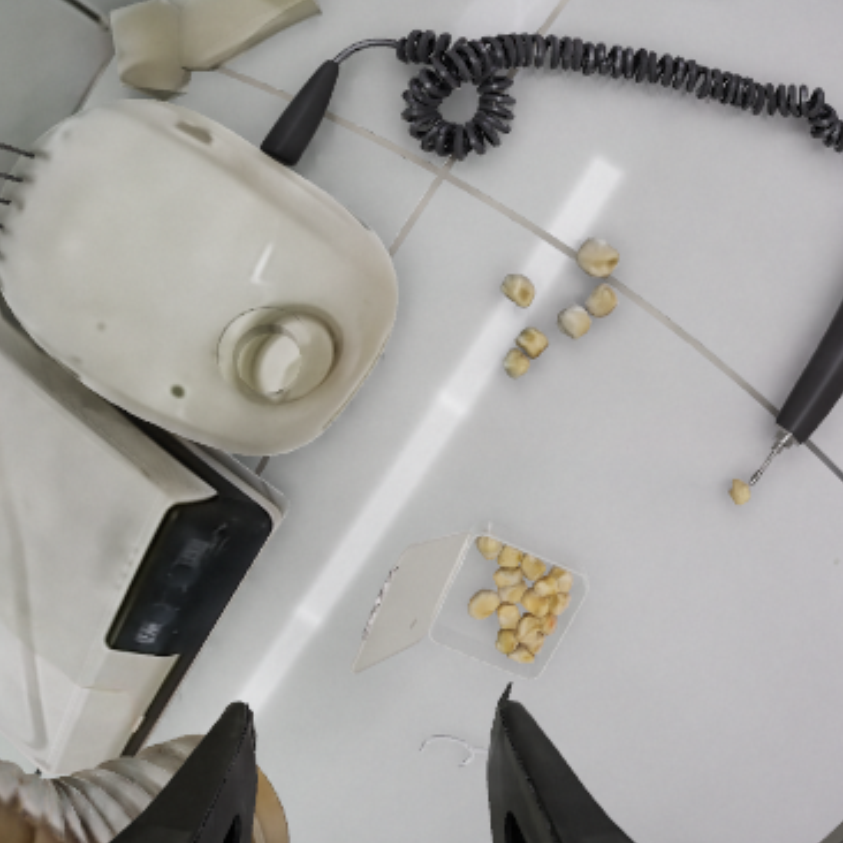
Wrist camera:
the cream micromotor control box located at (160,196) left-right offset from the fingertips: 2.7 inches left
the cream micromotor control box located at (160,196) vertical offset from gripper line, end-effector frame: 3.3 inches up
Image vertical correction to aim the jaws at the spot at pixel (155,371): Up
